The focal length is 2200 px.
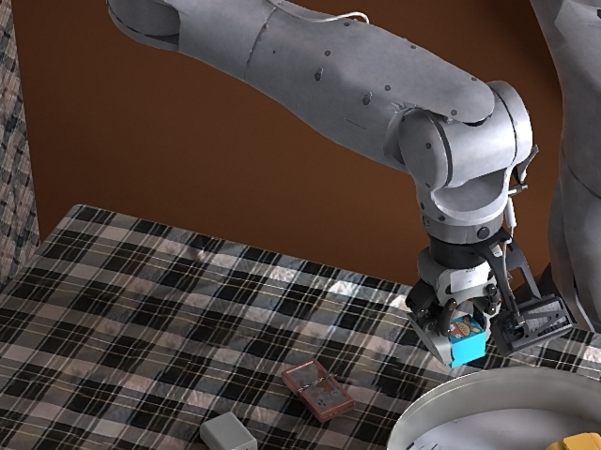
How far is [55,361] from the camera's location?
2.24 metres

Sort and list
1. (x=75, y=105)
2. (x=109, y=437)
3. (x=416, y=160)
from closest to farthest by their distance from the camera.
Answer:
(x=416, y=160) < (x=109, y=437) < (x=75, y=105)

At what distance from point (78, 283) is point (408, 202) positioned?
140.4 cm

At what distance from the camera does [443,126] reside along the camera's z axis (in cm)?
189.8

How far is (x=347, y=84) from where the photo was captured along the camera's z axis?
1903mm

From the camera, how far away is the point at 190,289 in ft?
7.62

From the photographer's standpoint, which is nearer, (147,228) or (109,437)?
(109,437)

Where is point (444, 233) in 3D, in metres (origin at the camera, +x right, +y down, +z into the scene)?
(0.129, 0.008, 1.968)

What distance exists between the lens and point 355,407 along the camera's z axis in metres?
2.17

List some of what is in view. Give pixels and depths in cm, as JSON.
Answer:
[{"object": "pink case", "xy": [334, 399], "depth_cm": 216.3}]

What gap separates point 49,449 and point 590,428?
52.4cm

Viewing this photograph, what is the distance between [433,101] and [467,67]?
2.11 m

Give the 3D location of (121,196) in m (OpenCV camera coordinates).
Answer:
(-0.300, -0.048, 3.702)

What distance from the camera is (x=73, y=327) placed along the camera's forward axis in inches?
89.68

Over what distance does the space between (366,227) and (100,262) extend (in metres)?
1.30

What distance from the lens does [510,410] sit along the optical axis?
7.068 ft

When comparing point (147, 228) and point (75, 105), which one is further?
point (75, 105)

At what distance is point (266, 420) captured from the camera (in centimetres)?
216.2
